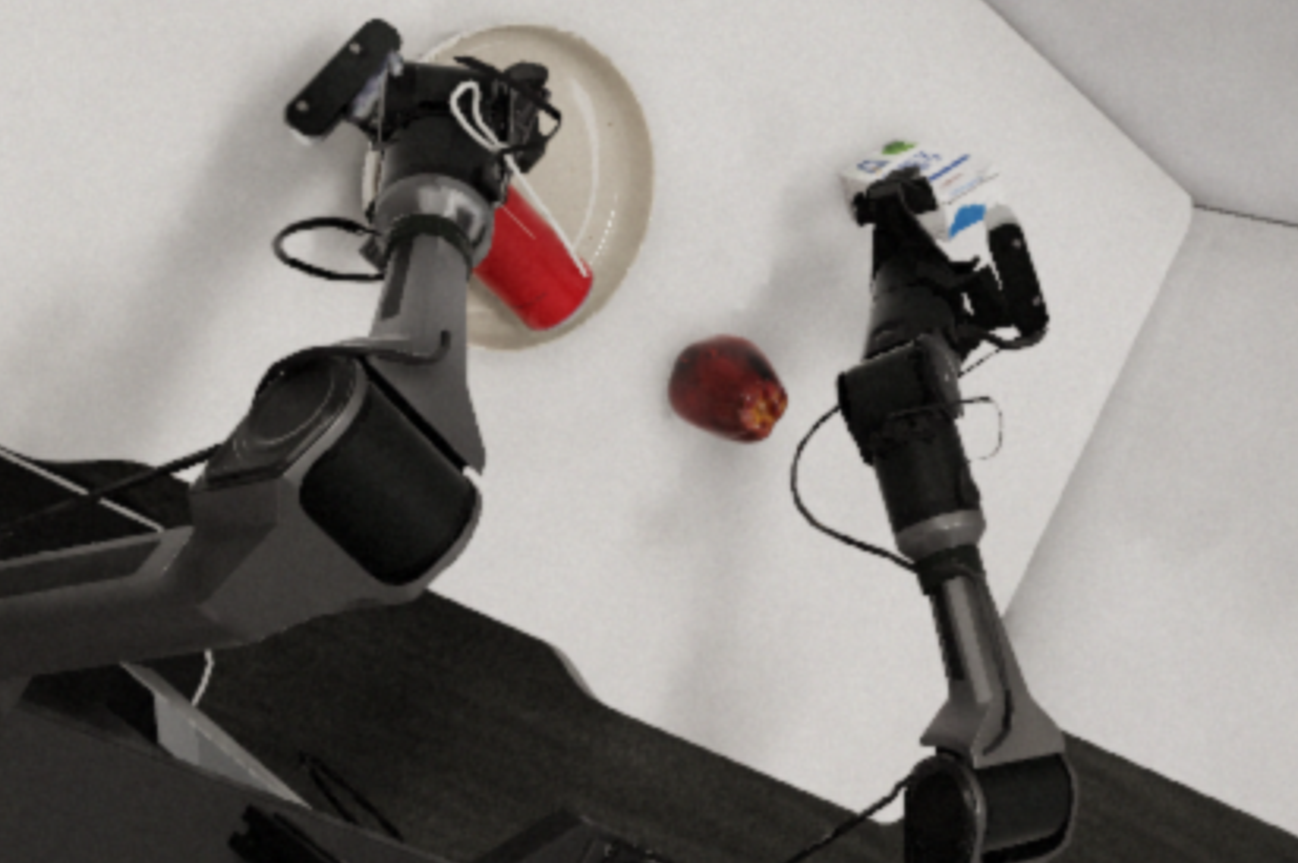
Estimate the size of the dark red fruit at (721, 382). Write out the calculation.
Real span ≈ 8.7 cm
Endpoints: (674, 359), (784, 414)
Span in pixels = √((784 − 674)² + (414 − 359)²) = 123 px
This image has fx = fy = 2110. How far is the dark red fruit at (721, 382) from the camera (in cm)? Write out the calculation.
Depth = focal length × real span ÷ span in pixels = 2110 × 8.7 ÷ 123 = 149.2 cm
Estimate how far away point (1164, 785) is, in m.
3.28
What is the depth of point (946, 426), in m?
1.28
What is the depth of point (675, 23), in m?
1.42
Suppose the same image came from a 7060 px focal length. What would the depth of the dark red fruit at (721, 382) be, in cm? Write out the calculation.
Depth = focal length × real span ÷ span in pixels = 7060 × 8.7 ÷ 123 = 499.4 cm
